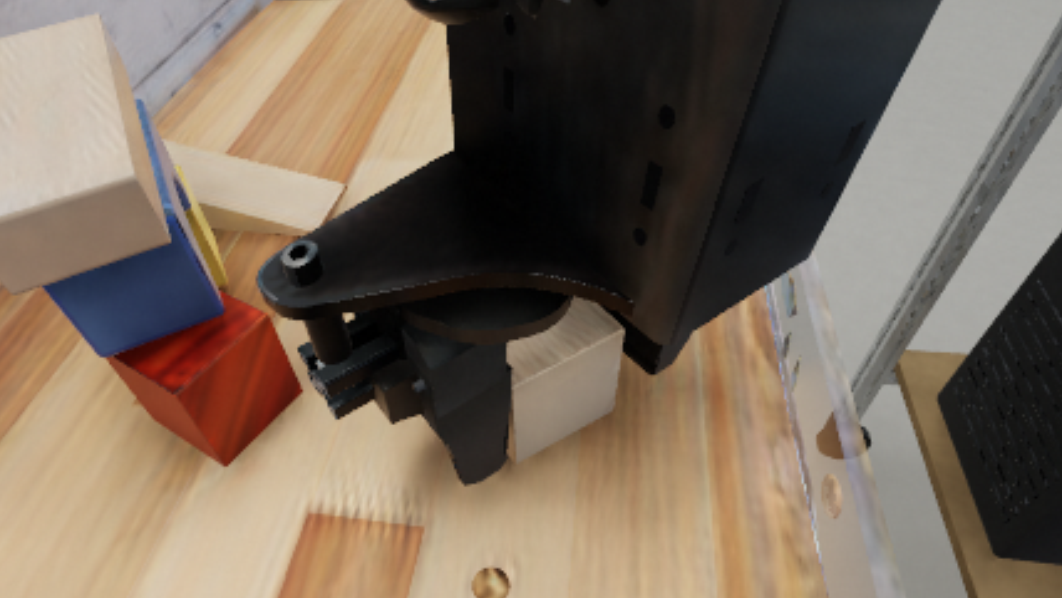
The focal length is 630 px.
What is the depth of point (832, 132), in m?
0.06
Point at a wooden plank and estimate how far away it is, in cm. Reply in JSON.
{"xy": [58, 80], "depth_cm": 13.6}
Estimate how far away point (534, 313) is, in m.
0.09
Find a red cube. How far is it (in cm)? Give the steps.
Location: (236, 383)
Endpoints: (181, 330), (261, 431)
Size in the image = √((261 − 181)² + (431 − 330)²) = 129 px
True size ≈ 3.2 cm
Depth = focal length × true size / size in the image = 630 × 3.2 / 129 = 15.6 cm
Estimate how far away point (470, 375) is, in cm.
10.0
